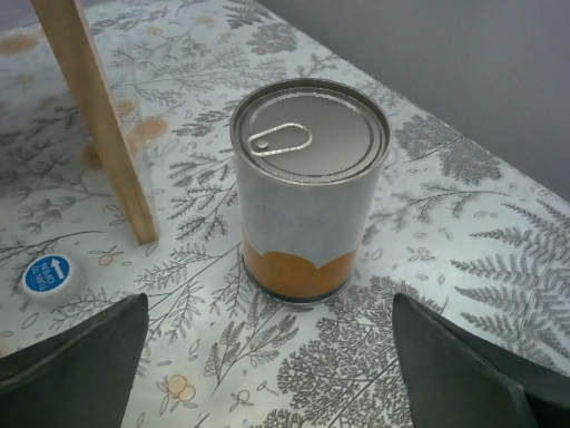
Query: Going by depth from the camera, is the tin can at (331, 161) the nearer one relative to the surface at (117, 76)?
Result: Yes
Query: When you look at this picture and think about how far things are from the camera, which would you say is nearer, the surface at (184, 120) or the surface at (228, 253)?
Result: The closer one is the surface at (228, 253).
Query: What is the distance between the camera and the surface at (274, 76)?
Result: Depth: 41.0 cm.
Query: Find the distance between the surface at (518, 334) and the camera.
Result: Close to 25.3 cm.
